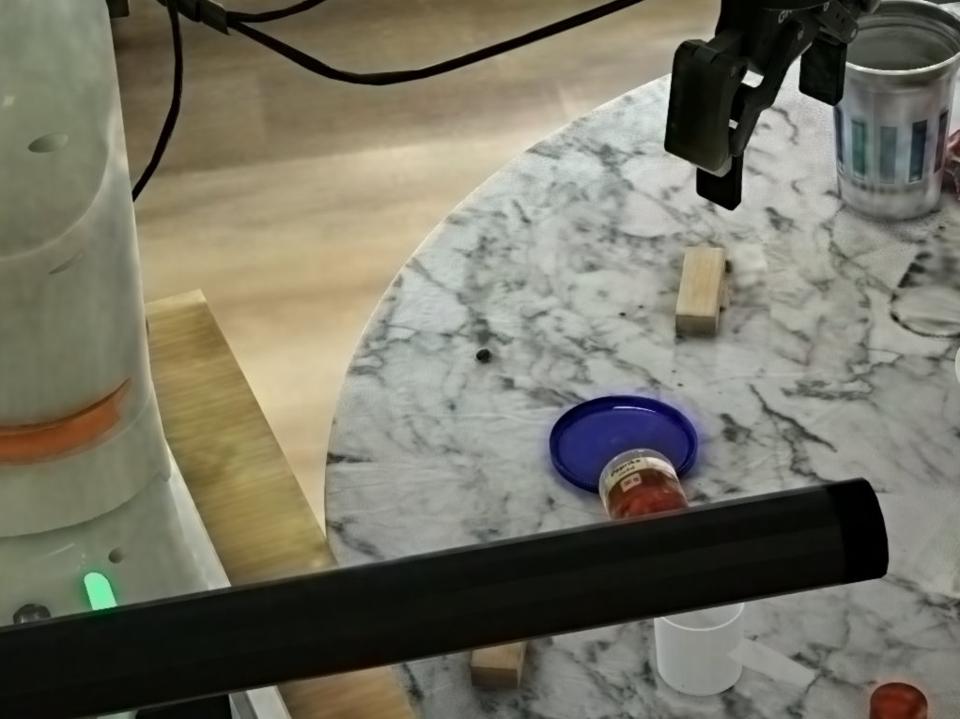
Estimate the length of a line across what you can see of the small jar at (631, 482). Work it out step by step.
Actual span ~ 4.4 cm
Opposite edges: (599, 490), (675, 473)
Span in pixels = sqrt((675 - 599)**2 + (490 - 473)**2) = 78 px
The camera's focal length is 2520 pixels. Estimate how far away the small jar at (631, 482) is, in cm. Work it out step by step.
Depth = focal length * actual span / span in pixels = 2520 * 4.4 / 78 = 142.2 cm
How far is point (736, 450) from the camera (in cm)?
148.2
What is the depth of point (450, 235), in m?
1.696
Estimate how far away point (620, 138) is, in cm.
178.1
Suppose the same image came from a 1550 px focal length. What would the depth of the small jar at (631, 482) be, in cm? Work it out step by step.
Depth = focal length * actual span / span in pixels = 1550 * 4.4 / 78 = 87.4 cm
